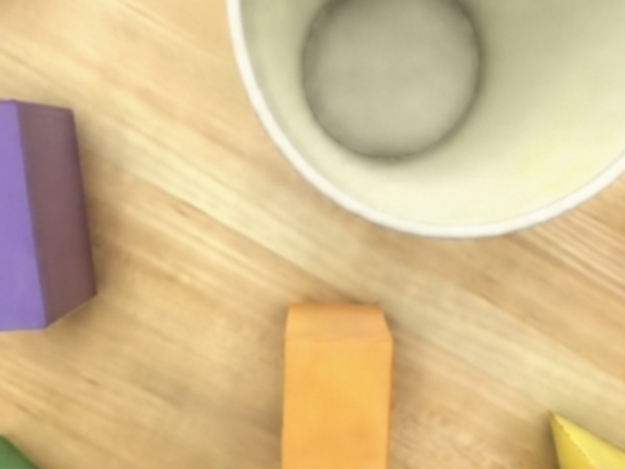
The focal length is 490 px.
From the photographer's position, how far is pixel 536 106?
0.379 feet

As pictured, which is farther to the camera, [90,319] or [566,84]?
[90,319]

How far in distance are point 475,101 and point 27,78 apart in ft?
0.551

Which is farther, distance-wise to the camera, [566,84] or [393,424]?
[393,424]

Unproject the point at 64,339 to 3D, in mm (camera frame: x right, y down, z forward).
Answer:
(-103, 43, 210)

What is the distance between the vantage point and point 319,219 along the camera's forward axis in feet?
0.662

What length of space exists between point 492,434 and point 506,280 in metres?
0.069

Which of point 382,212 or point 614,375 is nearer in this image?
point 382,212

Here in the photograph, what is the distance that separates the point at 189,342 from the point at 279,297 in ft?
0.139

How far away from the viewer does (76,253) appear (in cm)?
19.0

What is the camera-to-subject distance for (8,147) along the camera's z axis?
15.8 cm

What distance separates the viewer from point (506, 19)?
0.132 metres

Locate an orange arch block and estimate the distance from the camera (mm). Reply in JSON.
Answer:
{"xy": [344, 421], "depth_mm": 175}

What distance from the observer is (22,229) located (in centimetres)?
16.2

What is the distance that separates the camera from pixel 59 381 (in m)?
0.213

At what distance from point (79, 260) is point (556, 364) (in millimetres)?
201

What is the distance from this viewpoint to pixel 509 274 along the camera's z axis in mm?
206

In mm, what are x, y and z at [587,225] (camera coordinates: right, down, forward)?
(114, -4, 203)
